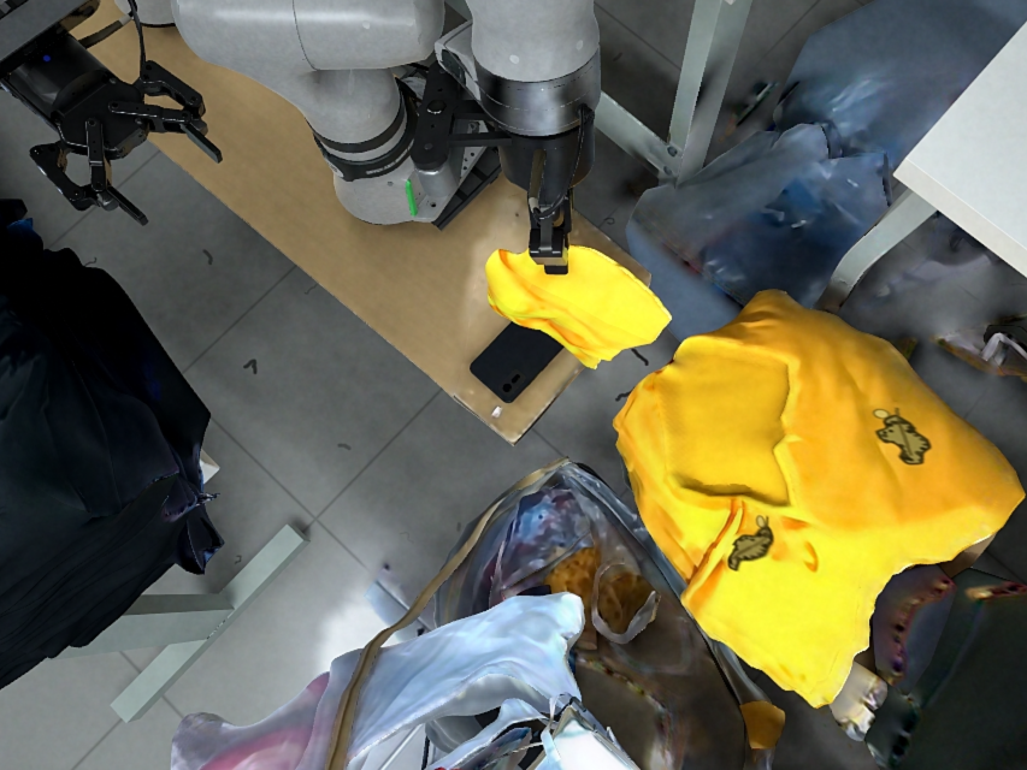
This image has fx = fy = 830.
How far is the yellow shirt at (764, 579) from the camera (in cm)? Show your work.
Physical size ≈ 19.8 cm
Endpoints: (715, 548), (853, 637)
Size in the image = √((853 − 715)² + (637 − 548)²) = 164 px
Depth = focal length × physical size / size in the image = 830 × 19.8 / 164 = 100.2 cm
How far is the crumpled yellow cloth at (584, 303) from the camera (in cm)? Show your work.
Physical size ≈ 17.5 cm
Endpoints: (494, 251), (650, 342)
Size in the image = √((650 − 494)² + (342 − 251)²) = 181 px
Depth = focal length × physical size / size in the image = 830 × 17.5 / 181 = 80.2 cm
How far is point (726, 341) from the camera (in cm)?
107.1
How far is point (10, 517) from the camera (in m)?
0.56
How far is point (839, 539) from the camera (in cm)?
98.8
